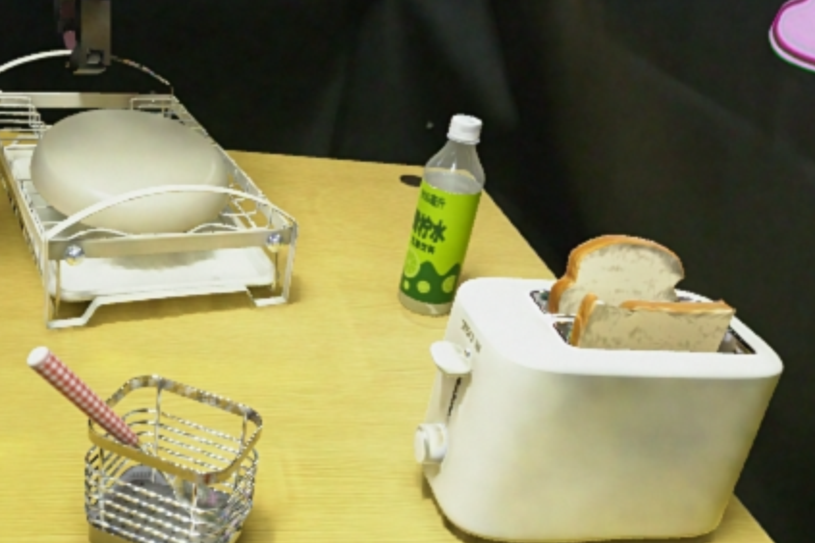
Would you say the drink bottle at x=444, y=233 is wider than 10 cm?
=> nope
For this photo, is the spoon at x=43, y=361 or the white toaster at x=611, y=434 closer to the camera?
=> the spoon
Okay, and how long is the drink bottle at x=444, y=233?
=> ~19.0 cm
